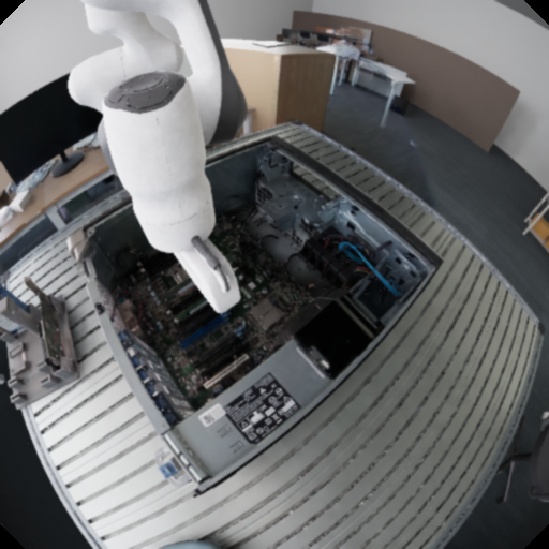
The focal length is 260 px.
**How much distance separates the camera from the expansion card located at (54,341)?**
about 34.5 centimetres

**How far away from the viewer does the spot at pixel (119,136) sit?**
about 14.7 centimetres

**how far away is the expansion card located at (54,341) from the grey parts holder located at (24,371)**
about 15.5 centimetres

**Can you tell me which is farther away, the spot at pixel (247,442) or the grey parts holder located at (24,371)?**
the grey parts holder located at (24,371)

